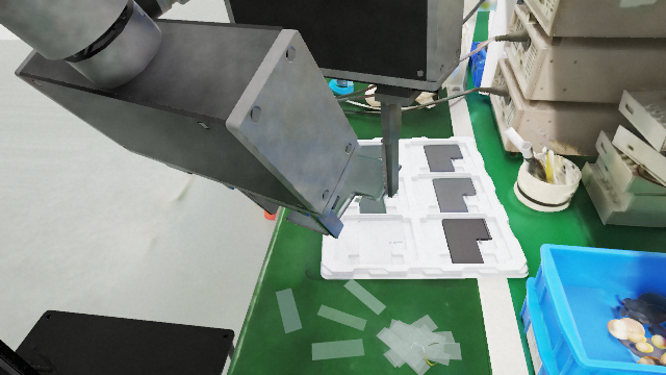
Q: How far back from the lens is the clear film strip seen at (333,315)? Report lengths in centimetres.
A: About 51.1 centimetres.
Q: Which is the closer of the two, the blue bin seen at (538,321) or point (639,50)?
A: It looks like the blue bin seen at (538,321) is nearer.
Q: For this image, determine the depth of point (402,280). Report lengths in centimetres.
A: The depth is 55.0 centimetres.
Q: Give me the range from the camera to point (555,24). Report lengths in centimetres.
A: 57.6 centimetres from the camera.
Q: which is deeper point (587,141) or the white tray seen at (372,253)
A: Point (587,141) sits farther back.
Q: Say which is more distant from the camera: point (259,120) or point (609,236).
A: That would be point (609,236).
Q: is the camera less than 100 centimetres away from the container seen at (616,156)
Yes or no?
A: yes
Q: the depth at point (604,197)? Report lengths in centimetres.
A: Close to 62.3 centimetres.
